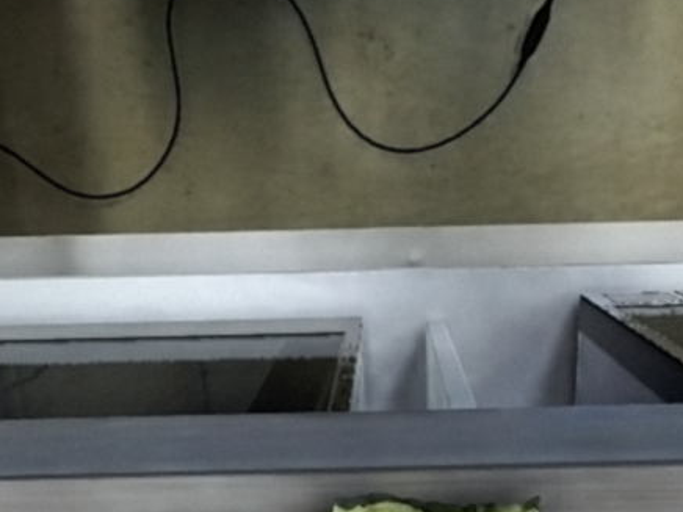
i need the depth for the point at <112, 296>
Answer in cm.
Roughly 58.1 centimetres.
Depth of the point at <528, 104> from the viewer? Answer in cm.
Roughly 100.8 centimetres.
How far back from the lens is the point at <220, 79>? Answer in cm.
Roughly 104.3 centimetres.
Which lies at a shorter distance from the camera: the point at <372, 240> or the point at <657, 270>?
The point at <657, 270>.
